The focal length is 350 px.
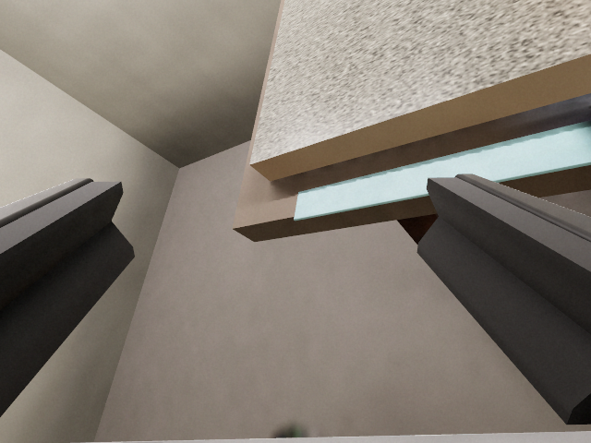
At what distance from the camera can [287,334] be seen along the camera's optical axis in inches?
56.52

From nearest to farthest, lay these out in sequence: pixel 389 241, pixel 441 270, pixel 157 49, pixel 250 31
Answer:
pixel 441 270, pixel 389 241, pixel 250 31, pixel 157 49

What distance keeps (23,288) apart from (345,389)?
4.278ft

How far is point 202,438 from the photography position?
1451mm

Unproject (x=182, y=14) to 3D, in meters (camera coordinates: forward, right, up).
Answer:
(1.489, -0.495, 0.904)

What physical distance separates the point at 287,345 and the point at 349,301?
1.052 ft

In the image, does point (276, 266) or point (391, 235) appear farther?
point (276, 266)

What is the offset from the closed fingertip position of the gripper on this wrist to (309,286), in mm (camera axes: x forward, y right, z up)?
(1369, 66, -285)

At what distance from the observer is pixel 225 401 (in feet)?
4.813

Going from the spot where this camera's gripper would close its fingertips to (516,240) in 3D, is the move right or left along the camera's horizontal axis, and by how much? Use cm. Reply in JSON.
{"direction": "right", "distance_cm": 4.2}

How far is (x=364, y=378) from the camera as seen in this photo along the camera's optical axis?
1.189 m

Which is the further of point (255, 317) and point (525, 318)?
point (255, 317)

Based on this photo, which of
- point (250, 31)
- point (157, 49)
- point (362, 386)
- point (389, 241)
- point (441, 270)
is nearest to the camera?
point (441, 270)

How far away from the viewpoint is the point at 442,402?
1.035 meters

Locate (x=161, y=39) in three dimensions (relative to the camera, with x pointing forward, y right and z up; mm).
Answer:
(1611, -638, 863)

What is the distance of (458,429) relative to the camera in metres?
0.988

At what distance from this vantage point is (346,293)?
4.478ft

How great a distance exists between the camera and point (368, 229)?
143.3cm

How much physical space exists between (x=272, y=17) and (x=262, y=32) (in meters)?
0.090

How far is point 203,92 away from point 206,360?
4.598 ft

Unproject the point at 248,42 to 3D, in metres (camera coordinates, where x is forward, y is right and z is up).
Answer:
(1.584, -0.216, 0.822)

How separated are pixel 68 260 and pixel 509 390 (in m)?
1.182

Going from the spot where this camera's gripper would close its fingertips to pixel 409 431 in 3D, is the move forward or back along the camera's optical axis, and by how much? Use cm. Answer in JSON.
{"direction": "forward", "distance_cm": 94.4}

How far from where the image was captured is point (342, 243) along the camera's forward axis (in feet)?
4.849

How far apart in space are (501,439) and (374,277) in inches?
53.20

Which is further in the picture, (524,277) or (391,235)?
(391,235)

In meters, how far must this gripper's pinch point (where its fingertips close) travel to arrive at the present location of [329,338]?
1.306
